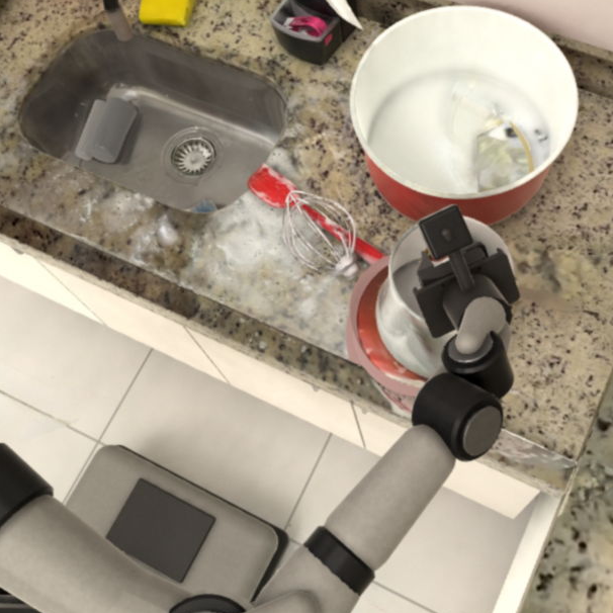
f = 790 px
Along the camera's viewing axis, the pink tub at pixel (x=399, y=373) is 39 inches out.
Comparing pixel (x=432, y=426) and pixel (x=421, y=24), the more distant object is pixel (x=421, y=24).
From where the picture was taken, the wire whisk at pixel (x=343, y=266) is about 43 inches away.
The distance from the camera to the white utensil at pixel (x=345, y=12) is 46 inches.
